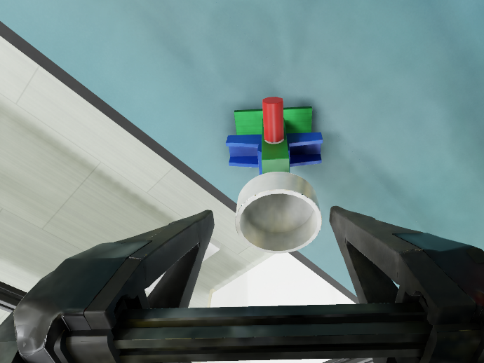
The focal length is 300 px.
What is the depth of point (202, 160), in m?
0.260
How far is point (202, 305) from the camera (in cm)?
164.8
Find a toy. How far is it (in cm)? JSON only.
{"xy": [265, 219], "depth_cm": 18.4}
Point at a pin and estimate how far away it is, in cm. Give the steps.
Position in the image: (271, 127)
Edges: (263, 119), (283, 119)
Apparent span = 283 − 263 = 20 px
Actual span ≈ 1.3 cm
Distance from the camera = focal length × actual span / apparent span = 300 × 1.3 / 20 = 19.5 cm
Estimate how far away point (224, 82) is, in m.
0.221
